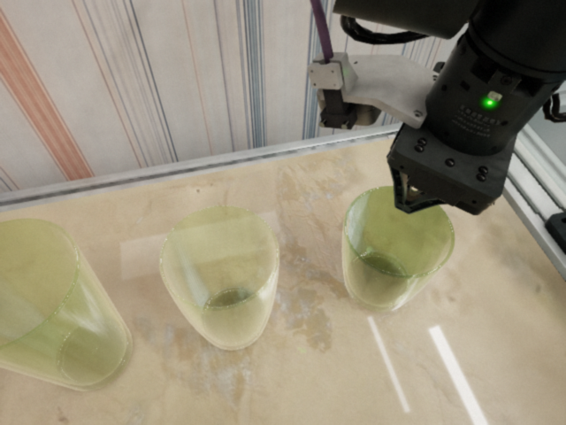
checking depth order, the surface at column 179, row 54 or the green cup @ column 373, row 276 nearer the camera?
the green cup @ column 373, row 276
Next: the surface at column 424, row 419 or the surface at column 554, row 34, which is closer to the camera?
the surface at column 554, row 34
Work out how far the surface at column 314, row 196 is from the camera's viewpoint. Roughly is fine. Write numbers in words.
forty-three centimetres
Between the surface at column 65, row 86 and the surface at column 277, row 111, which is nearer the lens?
the surface at column 65, row 86
